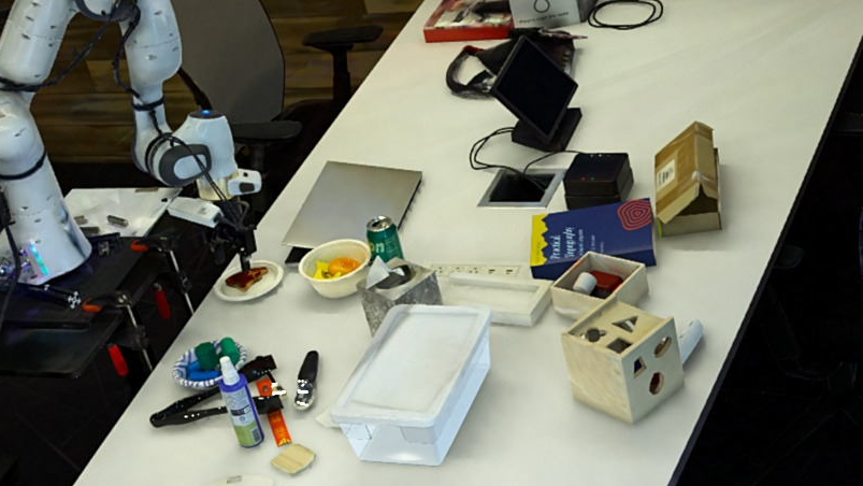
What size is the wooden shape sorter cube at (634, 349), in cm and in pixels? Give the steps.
Actual size ~ 23.2 cm
Edge pixels: (572, 397), (673, 320)
Size in pixels = sqrt((673 - 572)**2 + (397 - 320)**2) = 127 px
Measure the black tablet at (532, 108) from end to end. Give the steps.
Actual size ~ 20.5 cm
Edge pixels: (513, 142), (558, 66)
Size in pixels = sqrt((558 - 513)**2 + (142 - 66)**2) = 88 px
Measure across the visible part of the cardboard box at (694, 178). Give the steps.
Actual size ~ 12.8 cm
Edge pixels: (654, 180), (718, 177)
Size in pixels = sqrt((718 - 654)**2 + (180 - 177)**2) = 64 px
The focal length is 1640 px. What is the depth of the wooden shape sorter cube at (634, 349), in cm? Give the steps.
Distance = focal length * actual size / size in pixels = 1640 * 23.2 / 127 = 299.6 cm
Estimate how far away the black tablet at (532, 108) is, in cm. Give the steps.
Distance = focal length * actual size / size in pixels = 1640 * 20.5 / 88 = 382.0 cm
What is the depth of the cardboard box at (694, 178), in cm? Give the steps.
Distance = focal length * actual size / size in pixels = 1640 * 12.8 / 64 = 328.0 cm
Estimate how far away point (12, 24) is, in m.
3.120
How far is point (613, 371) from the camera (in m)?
2.762
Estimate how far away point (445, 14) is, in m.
4.360
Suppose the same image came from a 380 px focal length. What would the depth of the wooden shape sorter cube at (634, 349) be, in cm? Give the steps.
Distance = focal length * actual size / size in pixels = 380 * 23.2 / 127 = 69.4 cm
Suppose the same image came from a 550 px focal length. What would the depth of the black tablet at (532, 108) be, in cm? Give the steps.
Distance = focal length * actual size / size in pixels = 550 * 20.5 / 88 = 128.1 cm
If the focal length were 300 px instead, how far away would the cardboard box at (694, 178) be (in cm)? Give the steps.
Distance = focal length * actual size / size in pixels = 300 * 12.8 / 64 = 60.0 cm
